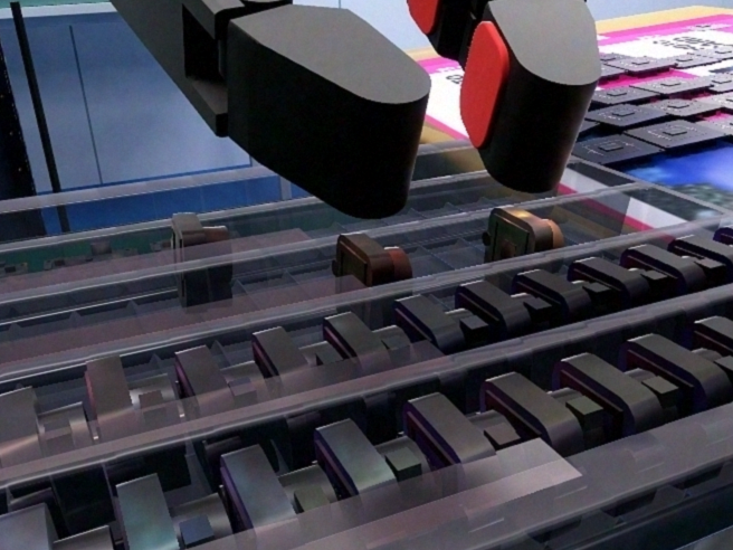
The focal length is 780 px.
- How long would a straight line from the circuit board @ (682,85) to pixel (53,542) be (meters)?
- Around 0.483 meters.
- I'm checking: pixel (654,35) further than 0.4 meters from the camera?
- Yes.
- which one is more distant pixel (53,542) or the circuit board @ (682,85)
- The circuit board @ (682,85).
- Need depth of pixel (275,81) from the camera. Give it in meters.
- Around 0.211 meters.
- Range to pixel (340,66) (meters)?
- Around 0.205 meters.
